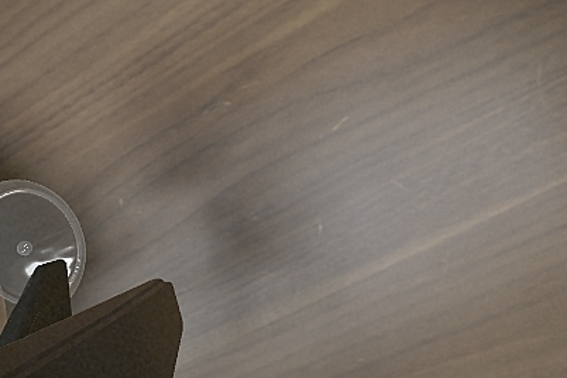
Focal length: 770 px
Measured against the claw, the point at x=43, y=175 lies left.
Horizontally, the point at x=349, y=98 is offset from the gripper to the left.
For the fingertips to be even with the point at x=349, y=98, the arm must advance 18.0 cm.
